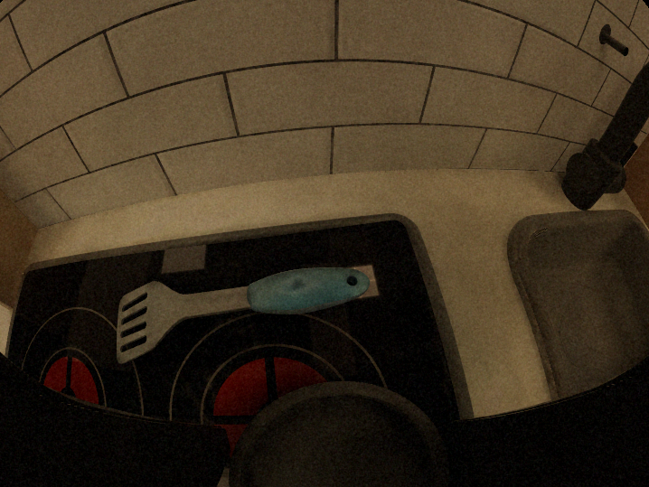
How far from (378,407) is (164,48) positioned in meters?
0.159

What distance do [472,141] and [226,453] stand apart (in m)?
0.204

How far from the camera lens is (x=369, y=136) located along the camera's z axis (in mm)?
147

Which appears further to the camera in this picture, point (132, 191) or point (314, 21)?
point (132, 191)

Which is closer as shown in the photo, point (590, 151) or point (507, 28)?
point (507, 28)

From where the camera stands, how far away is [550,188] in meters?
0.173

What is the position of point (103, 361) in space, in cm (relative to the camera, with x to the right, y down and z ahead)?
(-10.8, 5.7, 9.8)

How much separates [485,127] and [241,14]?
0.150 m

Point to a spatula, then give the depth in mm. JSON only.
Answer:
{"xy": [283, 294], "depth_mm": 109}

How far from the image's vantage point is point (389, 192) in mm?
161

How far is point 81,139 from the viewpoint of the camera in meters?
0.106

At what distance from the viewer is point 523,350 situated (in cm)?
10.9

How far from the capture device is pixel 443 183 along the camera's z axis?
167 millimetres

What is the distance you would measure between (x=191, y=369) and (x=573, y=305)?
12.07 inches

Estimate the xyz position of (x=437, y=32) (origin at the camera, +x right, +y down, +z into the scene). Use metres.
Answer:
(0.052, -0.097, 0.095)

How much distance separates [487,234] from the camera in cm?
14.6

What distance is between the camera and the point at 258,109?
0.404ft
